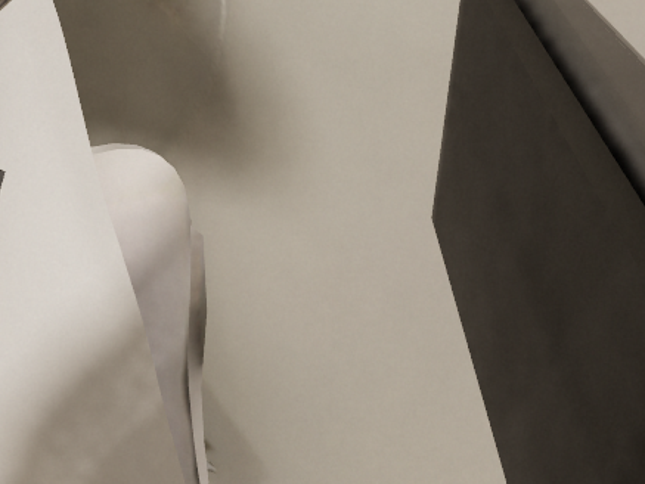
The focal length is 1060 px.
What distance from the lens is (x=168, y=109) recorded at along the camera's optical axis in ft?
1.011

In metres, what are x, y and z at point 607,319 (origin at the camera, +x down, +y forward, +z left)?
(0.004, 0.052, -0.013)

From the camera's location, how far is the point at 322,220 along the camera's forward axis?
1.011 ft

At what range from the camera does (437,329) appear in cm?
31.7

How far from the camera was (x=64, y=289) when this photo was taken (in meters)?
0.159

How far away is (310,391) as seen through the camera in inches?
14.90

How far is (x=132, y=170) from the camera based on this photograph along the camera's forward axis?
16.6 centimetres

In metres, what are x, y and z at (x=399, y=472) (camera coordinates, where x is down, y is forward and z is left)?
(0.081, 0.386, -0.026)

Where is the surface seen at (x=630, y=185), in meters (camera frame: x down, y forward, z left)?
(-0.003, 0.054, -0.015)

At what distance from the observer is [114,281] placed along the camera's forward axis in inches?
6.50

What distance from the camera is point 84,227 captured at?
0.504ft

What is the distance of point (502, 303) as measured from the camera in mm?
72
